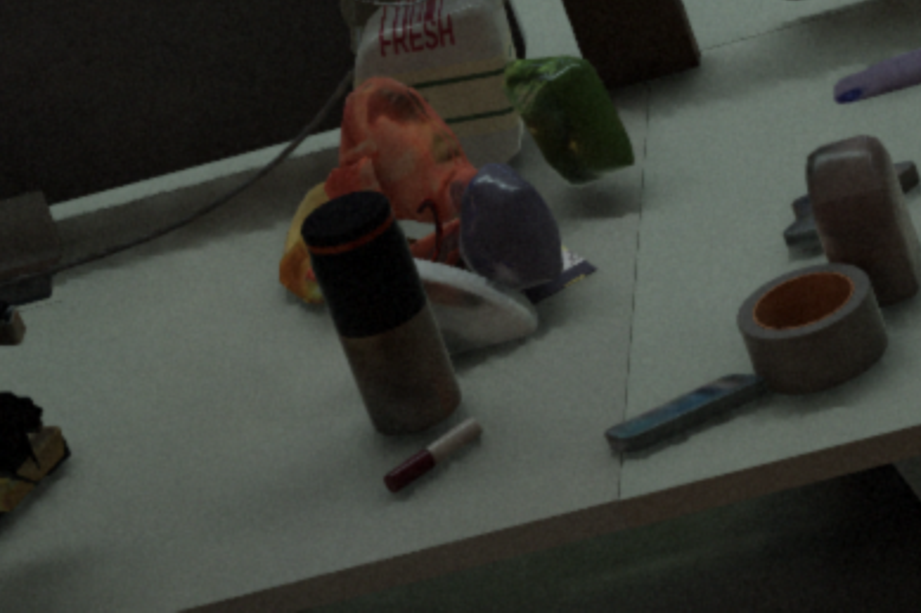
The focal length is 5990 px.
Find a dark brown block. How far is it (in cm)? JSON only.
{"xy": [642, 5], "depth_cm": 487.2}
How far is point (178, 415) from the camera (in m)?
4.641
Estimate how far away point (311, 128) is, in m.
4.918
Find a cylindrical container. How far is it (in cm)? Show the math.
Location: (398, 315)
Edges: (338, 196), (423, 430)
Span in the image = sqrt((423 - 338)^2 + (430 - 196)^2) = 249 px
Actual span ≈ 18.8 cm
Depth = focal length * actual span / span in the image = 5990 * 18.8 / 249 = 452.3 cm
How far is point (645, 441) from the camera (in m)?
4.358
